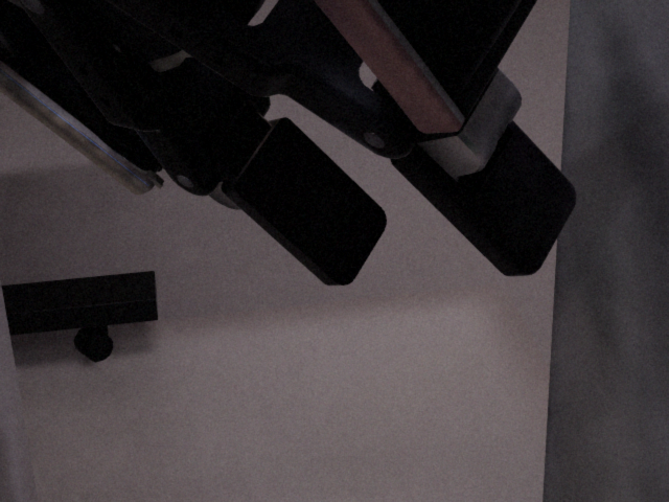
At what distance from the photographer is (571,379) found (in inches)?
20.12

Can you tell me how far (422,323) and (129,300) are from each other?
338 millimetres

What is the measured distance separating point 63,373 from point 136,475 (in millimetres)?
217

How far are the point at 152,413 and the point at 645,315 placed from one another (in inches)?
38.85

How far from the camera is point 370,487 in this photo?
1260 mm

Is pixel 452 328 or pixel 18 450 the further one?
pixel 452 328

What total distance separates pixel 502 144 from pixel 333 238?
2.35 inches

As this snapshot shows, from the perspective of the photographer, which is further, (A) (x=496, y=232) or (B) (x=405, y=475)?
(B) (x=405, y=475)

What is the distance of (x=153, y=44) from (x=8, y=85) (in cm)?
5.6

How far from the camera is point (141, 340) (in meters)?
1.518

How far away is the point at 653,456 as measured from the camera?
1.552ft

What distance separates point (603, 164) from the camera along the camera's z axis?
460 millimetres

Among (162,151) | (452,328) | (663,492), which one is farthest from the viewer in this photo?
(452,328)

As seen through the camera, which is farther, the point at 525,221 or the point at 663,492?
the point at 663,492

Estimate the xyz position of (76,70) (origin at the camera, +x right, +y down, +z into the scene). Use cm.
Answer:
(-5.1, -3.6, 26.1)

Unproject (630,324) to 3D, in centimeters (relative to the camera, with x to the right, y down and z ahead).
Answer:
(10.5, 2.6, 46.7)

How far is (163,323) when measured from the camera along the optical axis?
1.550 metres

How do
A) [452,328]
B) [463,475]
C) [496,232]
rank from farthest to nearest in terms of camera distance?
1. [452,328]
2. [463,475]
3. [496,232]

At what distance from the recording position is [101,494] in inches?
49.94

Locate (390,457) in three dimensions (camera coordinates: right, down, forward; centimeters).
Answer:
(5.5, 20.4, 130.1)

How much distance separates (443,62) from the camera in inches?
8.05

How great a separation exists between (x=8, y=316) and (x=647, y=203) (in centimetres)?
110.1

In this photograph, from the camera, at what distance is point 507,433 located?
4.357ft
